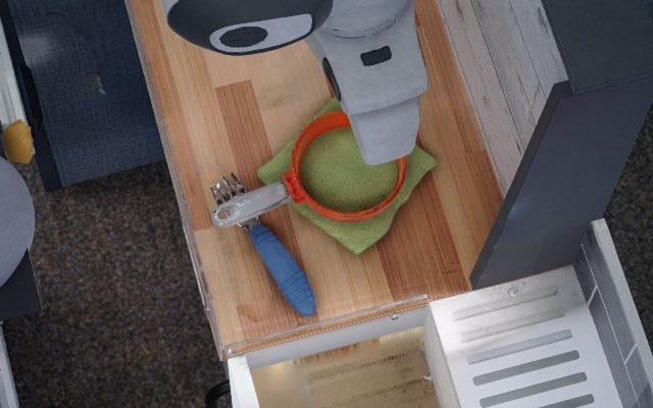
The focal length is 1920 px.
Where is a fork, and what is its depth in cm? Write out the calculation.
Pixel: (290, 282)
Edges: (270, 272), (293, 258)
Size in pixels = sqrt((293 - 270)^2 + (272 - 258)^2) = 27 px
Actual size ≈ 2.1 cm
Distance = focal length * actual size / size in pixels = 1920 * 2.1 / 27 = 149.3 cm
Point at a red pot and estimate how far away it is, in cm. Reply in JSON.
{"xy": [291, 185], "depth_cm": 148.4}
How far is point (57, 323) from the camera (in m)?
2.03
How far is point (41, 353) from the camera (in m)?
2.02
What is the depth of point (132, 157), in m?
2.07
